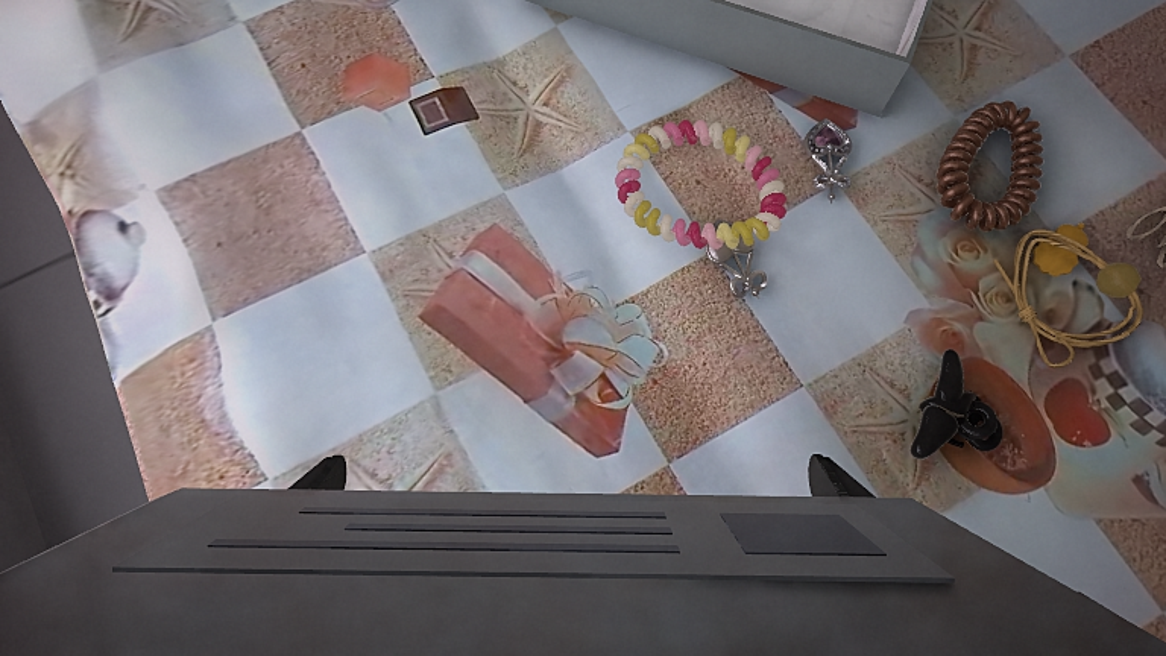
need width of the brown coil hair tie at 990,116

42 millimeters.

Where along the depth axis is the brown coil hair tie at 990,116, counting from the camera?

335 millimeters.

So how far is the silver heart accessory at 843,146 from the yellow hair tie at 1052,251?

96 millimeters.

